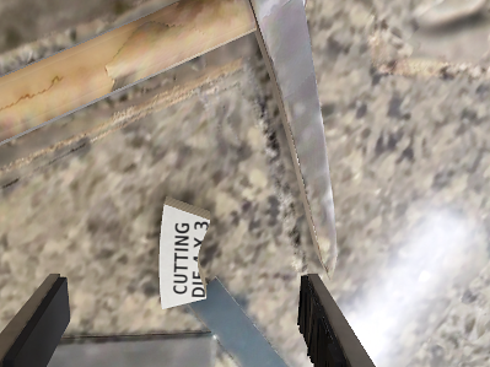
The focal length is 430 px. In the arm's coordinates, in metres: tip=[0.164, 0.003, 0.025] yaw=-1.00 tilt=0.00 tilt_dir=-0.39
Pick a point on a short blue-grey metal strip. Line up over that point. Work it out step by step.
Short blue-grey metal strip: at (233, 329)
Going straight down, the gripper lands at: (188, 252)
Offset right in the picture ≈ 0.024 m
Offset up in the picture ≈ -0.048 m
Picture right, in the arm's axes = (cos(yaw), sin(yaw)) = (cos(-1.00), sin(-1.00)) = (0.540, -0.841)
Picture up, in the arm's axes = (-sin(yaw), cos(yaw)) = (0.841, 0.540)
Move = offset right * picture right + offset up * picture up = 0.024 * (0.540, -0.841) + (-0.048) * (0.841, 0.540) = (-0.027, -0.046) m
New position = tip + move = (0.164, 0.003) + (-0.027, -0.046) = (0.137, -0.043) m
Distance to move = sqrt((-0.027)^2 + (-0.046)^2) = 0.053 m
Lined up before moving (within 0.02 m)? 0.053 >= 0.02, so no
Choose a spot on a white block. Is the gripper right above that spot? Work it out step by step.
White block: at (182, 235)
Going straight down, the gripper lands at: (188, 252)
Offset right in the picture ≈ -0.003 m
Offset up in the picture ≈ 0.009 m
Picture right, in the arm's axes = (cos(yaw), sin(yaw)) = (cos(-1.00), sin(-1.00)) = (0.540, -0.841)
Picture up, in the arm's axes = (-sin(yaw), cos(yaw)) = (0.841, 0.540)
Move = offset right * picture right + offset up * picture up = -0.003 * (0.540, -0.841) + 0.009 * (0.841, 0.540) = (0.006, 0.007) m
New position = tip + move = (0.164, 0.003) + (0.006, 0.007) = (0.170, 0.010) m
Distance to move = sqrt(0.006^2 + 0.007^2) = 0.009 m
Lined up (within 0.02 m)? 0.009 < 0.02, so yes
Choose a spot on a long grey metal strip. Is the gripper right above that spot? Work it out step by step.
Long grey metal strip: at (160, 355)
Going straight down, the gripper lands at: (188, 252)
Offset right in the picture ≈ -0.016 m
Offset up in the picture ≈ -0.065 m
Picture right, in the arm's axes = (cos(yaw), sin(yaw)) = (cos(-1.00), sin(-1.00)) = (0.540, -0.841)
Picture up, in the arm's axes = (-sin(yaw), cos(yaw)) = (0.841, 0.540)
Move = offset right * picture right + offset up * picture up = -0.016 * (0.540, -0.841) + (-0.065) * (0.841, 0.540) = (-0.063, -0.022) m
New position = tip + move = (0.164, 0.003) + (-0.063, -0.022) = (0.101, -0.019) m
Distance to move = sqrt((-0.063)^2 + (-0.022)^2) = 0.067 m
Lined up (within 0.02 m)? 0.067 >= 0.02, so no
